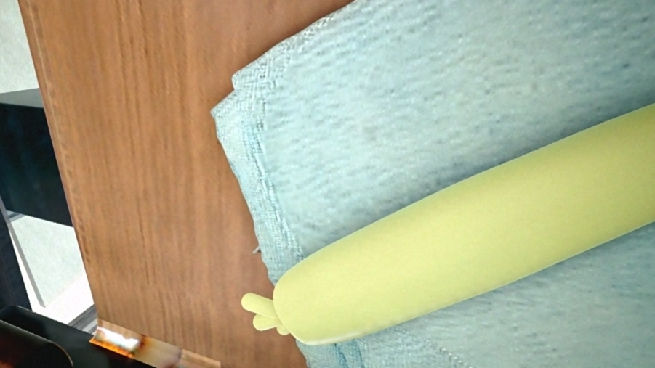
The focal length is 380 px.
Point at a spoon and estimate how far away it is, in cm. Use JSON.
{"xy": [597, 192], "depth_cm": 5.8}
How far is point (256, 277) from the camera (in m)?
0.120
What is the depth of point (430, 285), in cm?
7.2
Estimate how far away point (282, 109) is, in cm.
8.5
